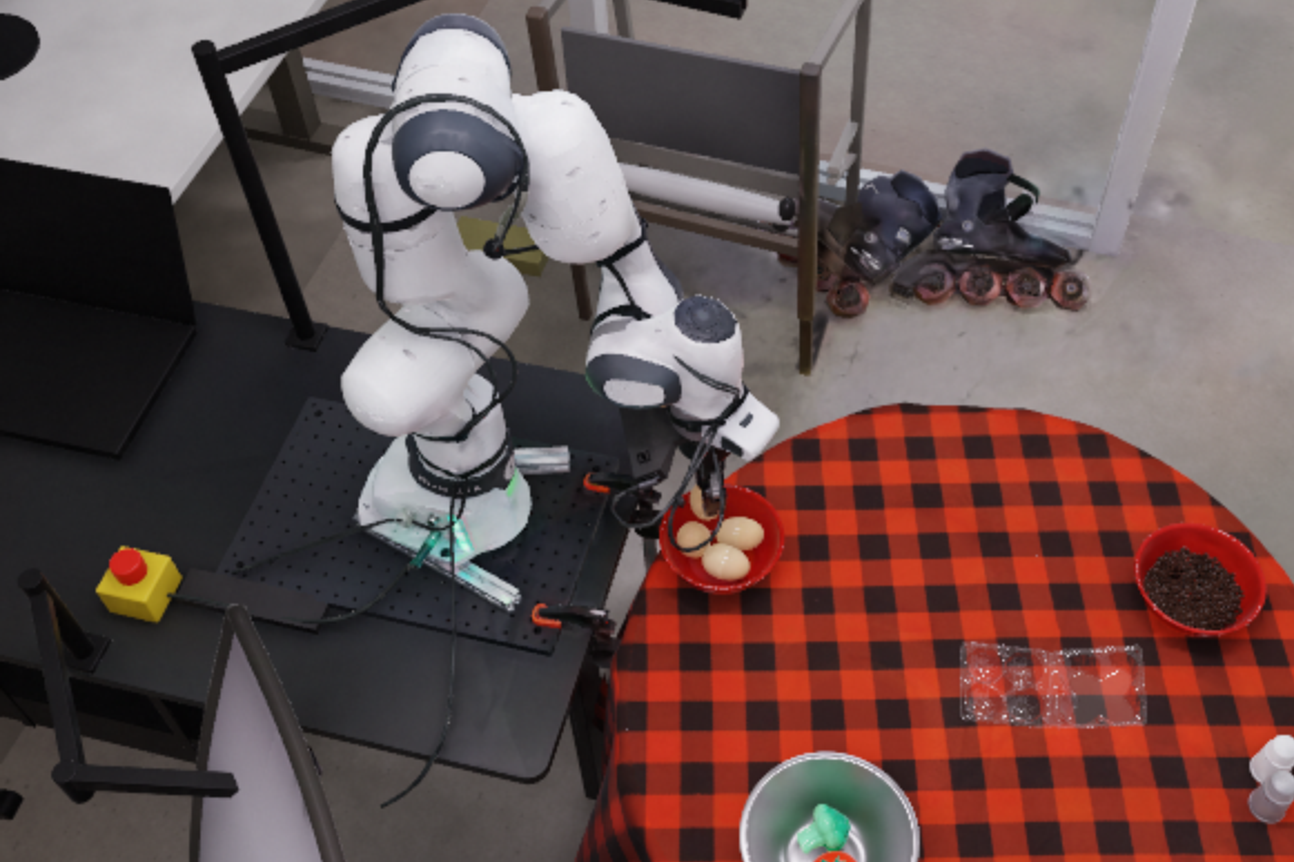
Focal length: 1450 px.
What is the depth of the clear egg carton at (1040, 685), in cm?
171.8
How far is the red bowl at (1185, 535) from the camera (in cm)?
176.5
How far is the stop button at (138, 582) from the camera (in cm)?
180.2
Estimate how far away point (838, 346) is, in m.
3.108
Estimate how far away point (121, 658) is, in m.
1.814
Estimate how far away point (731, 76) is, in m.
2.519
